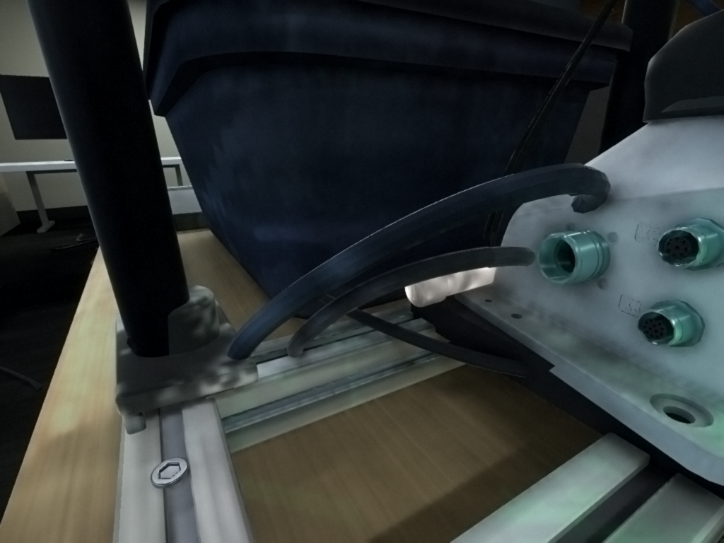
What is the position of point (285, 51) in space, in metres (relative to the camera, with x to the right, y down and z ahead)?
(-0.041, -0.119, 0.198)

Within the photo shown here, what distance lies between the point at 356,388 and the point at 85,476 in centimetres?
13.8

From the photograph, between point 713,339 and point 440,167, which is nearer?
point 713,339

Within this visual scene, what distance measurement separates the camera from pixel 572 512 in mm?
113

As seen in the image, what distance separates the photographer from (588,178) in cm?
13.0

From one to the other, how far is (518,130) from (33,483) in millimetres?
403

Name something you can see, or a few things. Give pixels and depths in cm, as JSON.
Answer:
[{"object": "black cable", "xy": [295, 348], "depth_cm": 18.2}]

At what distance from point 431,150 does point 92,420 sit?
0.951ft

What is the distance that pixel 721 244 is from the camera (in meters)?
0.118

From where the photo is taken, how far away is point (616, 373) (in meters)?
0.146

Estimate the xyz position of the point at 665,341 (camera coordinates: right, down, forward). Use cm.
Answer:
(11.0, 2.5, 13.3)

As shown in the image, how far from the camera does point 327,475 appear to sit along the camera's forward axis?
0.175 metres

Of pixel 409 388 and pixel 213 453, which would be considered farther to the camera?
pixel 409 388

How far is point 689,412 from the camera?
0.418 ft

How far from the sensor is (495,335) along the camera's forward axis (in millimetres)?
188

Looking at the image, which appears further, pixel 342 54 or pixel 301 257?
pixel 301 257

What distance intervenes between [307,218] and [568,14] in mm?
250

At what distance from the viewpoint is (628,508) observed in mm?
120
